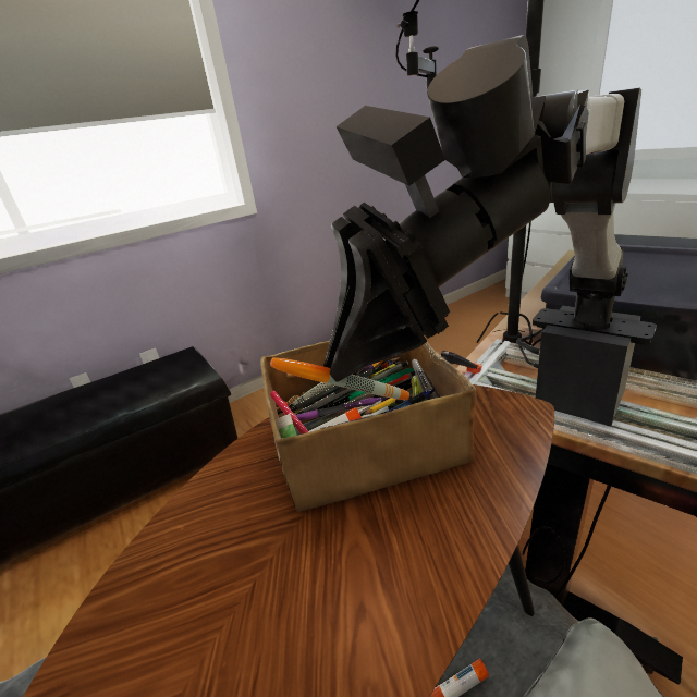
What's the depth of the glue stick at column 466, row 675 in this frame in cm? -> 68.2 cm.
What's the depth of the purple gripped pen at column 312, row 415 in this frame in cm? -> 56.9 cm.
What's the depth of the surface at column 184, row 549 in this frame in cm? -> 45.9 cm.
What's the depth of the surface at column 64, row 474 in this frame in cm? -> 157.7 cm.
What's the depth of the surface at column 321, row 597 in this frame in cm? -> 39.3 cm.
What's the depth of the surface at column 13, row 467 in this frame in cm? -> 147.3 cm.
quick q: the surface at column 206, row 481 farther from cam than the surface at column 54, row 650? -> Yes.
i need the depth for the surface at column 285, row 500
[cm] -> 50.4 cm.
